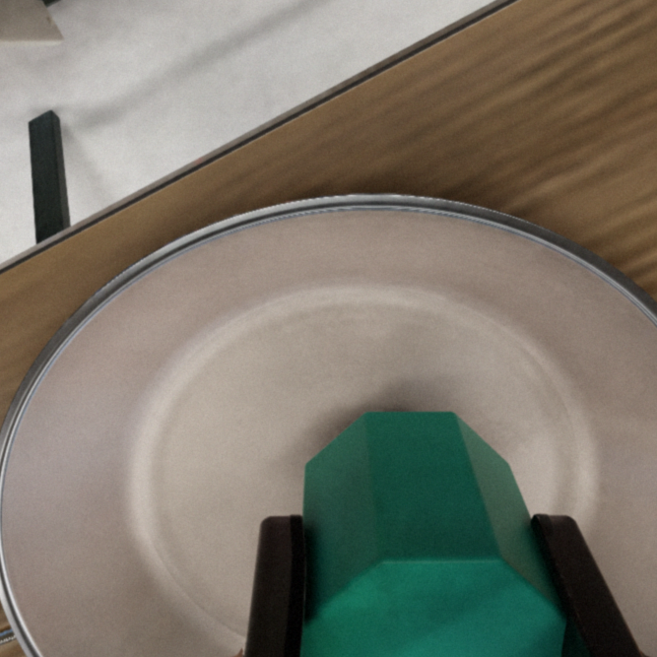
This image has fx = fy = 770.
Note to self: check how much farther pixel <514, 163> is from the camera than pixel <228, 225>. 21 mm, approximately.
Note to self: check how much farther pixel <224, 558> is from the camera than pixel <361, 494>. 54 mm, approximately.
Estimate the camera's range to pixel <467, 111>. Estimated at 135 mm.
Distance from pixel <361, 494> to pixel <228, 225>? Roughly 45 mm in a straight line.
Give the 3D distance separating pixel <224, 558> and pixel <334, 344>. Straight line: 56 mm.
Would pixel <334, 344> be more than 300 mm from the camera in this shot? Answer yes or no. No.
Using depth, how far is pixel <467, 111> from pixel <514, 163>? They're about 13 mm apart.
